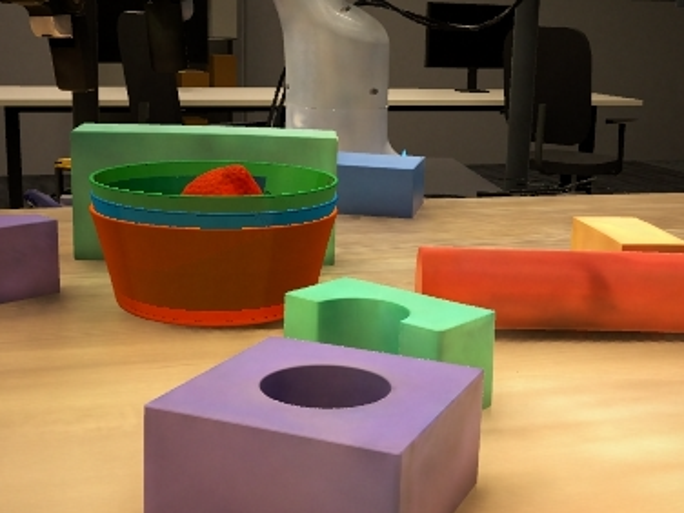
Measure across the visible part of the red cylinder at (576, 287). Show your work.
Actual size ≈ 3.7 cm
Opposite edges: (575, 329), (577, 251)
Size in the image = √((577 − 575)² + (329 − 251)²) = 78 px
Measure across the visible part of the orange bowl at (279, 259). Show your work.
Actual size ≈ 10.0 cm
Opposite edges: (107, 264), (321, 268)
Size in the image = √((321 − 107)² + (268 − 264)²) = 214 px
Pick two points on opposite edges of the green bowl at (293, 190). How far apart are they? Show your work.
Actual size ≈ 11.2 cm
Opposite edges: (90, 186), (336, 186)
Size in the image = 336 − 90 = 246 px
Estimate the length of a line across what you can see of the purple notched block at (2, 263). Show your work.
Actual size ≈ 4.6 cm
Opposite edges: (2, 214), (2, 303)
Size in the image = 303 − 214 = 89 px
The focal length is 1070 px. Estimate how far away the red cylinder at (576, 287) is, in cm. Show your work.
Distance = focal length × actual size / size in the image = 1070 × 3.7 / 78 = 50.8 cm
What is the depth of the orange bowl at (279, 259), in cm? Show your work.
Distance = focal length × actual size / size in the image = 1070 × 10.0 / 214 = 50.0 cm
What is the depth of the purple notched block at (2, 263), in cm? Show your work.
Distance = focal length × actual size / size in the image = 1070 × 4.6 / 89 = 55.3 cm
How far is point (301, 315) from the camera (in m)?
0.41
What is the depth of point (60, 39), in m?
0.54
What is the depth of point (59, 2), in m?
0.51
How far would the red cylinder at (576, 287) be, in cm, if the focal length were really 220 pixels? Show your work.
Distance = focal length × actual size / size in the image = 220 × 3.7 / 78 = 10.4 cm
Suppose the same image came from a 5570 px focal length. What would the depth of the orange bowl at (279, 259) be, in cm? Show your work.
Distance = focal length × actual size / size in the image = 5570 × 10.0 / 214 = 260.3 cm
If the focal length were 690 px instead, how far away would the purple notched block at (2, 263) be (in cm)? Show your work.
Distance = focal length × actual size / size in the image = 690 × 4.6 / 89 = 35.7 cm
